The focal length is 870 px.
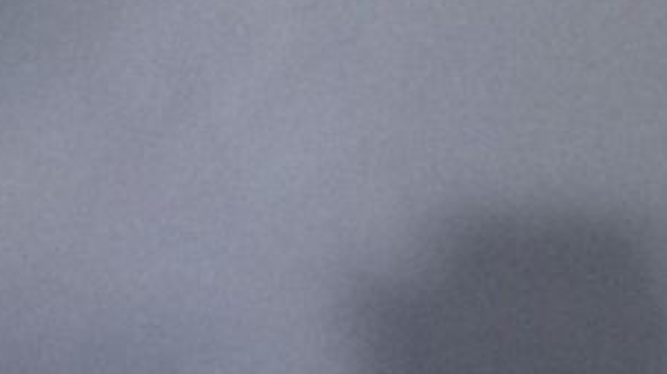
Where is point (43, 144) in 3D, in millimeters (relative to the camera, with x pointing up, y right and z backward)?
(9, -62, -184)

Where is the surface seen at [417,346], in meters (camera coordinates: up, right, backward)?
(-0.035, 0.018, -0.197)

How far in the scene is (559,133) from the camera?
7.55 inches

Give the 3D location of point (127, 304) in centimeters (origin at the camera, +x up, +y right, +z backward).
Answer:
(-2.6, -4.6, -19.1)

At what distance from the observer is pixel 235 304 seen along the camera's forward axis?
0.632 ft

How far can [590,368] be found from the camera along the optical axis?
0.20 m

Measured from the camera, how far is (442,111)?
18.9 centimetres

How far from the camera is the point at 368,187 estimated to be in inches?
7.50

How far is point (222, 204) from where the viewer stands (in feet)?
0.62

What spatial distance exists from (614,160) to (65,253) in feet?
0.40

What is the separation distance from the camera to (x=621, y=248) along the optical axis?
197 millimetres

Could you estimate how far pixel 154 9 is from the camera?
181mm

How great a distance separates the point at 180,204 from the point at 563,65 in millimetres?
87

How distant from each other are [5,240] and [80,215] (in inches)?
0.69

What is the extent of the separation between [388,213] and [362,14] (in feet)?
0.14

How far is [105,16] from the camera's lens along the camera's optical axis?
180 mm

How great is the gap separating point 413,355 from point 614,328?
0.04m
